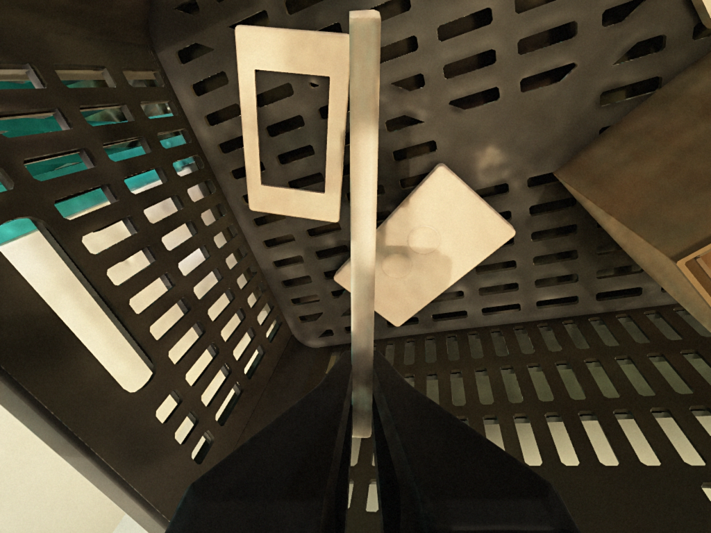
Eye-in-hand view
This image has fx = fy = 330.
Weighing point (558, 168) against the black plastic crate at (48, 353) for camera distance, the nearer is the black plastic crate at (48, 353).
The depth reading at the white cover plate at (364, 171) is 7.9 cm.
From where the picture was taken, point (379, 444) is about 9.7 cm away.
